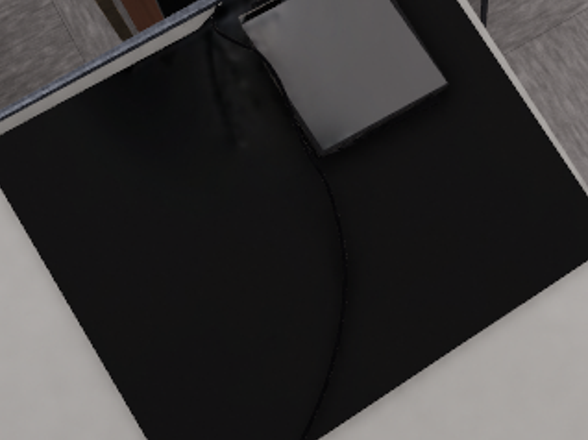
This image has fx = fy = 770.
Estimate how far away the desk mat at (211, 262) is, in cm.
59.5
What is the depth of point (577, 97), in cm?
134.0
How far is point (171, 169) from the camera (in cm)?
60.2
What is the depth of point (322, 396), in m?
0.565
